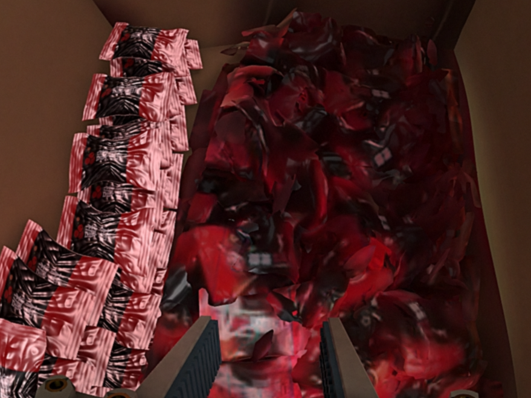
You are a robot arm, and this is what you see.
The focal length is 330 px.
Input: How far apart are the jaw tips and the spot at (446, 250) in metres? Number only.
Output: 0.107
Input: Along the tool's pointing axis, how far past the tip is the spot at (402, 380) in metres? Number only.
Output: 0.027
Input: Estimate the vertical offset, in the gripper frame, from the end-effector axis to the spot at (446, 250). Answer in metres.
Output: up by 0.025
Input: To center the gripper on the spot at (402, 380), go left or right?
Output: right
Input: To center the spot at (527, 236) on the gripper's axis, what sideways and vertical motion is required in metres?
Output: right by 0.141 / up by 0.034
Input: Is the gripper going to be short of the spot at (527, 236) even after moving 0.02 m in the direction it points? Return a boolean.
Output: true
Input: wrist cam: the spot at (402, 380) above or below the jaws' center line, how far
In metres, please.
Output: down by 0.041
